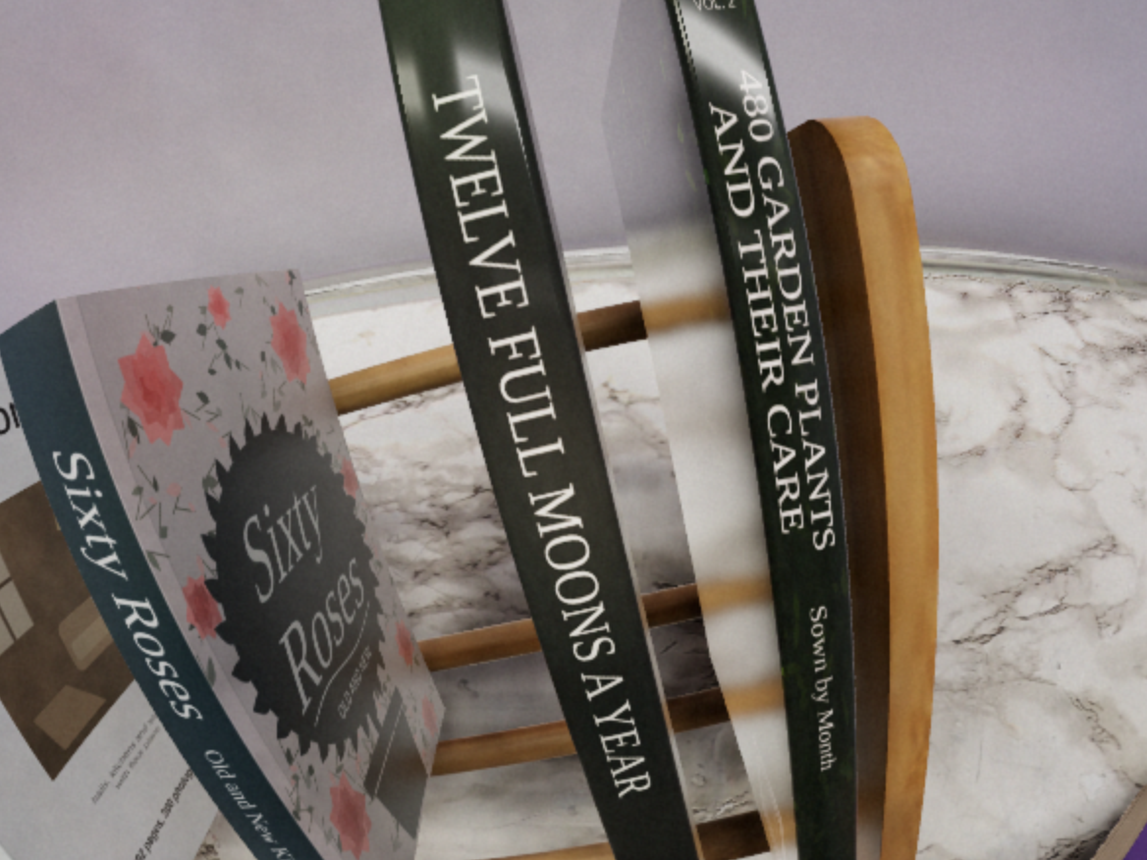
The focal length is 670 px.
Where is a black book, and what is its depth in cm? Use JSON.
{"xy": [464, 75], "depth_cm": 6.6}
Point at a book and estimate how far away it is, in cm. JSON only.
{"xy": [328, 774], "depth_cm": 16.6}
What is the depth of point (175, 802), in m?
0.209
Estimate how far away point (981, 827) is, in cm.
26.4
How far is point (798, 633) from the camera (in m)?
0.099
